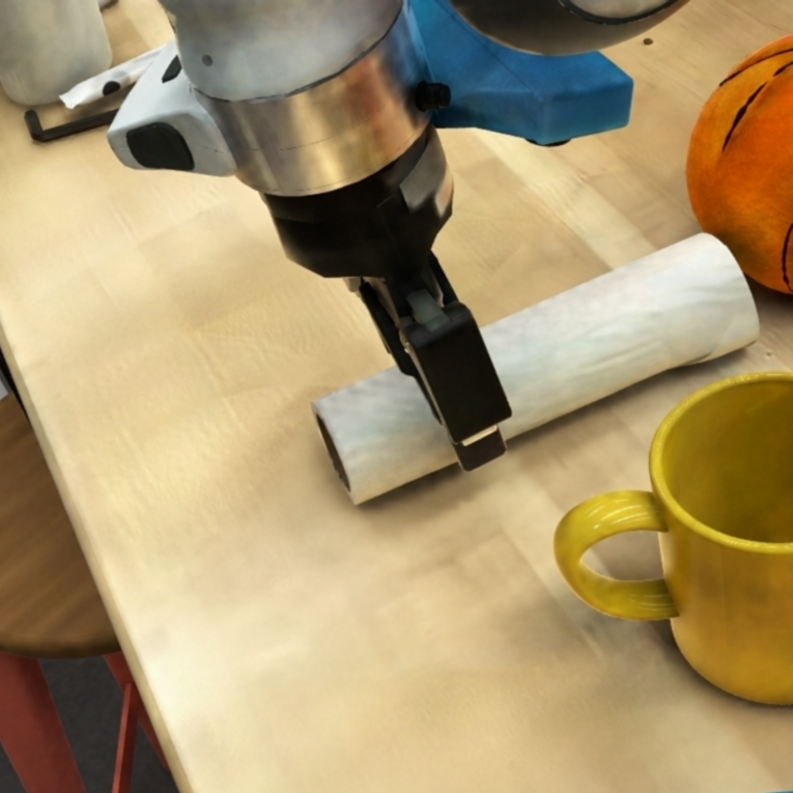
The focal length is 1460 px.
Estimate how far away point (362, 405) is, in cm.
66.1
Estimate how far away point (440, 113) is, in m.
0.562
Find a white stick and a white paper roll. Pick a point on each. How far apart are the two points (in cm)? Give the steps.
White stick: at (73, 97), depth ≈ 99.1 cm
White paper roll: at (604, 356), depth ≈ 66.4 cm
Difference in the image plane ≈ 33.9 cm
Depth difference = 99.1 - 66.4 = 32.7 cm
Distance = √(difference in the image plane² + depth difference²) = √(33.9² + 32.7²) = 47.1 cm
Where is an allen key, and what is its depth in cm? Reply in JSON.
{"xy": [91, 124], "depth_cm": 98.5}
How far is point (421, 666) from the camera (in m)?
0.616
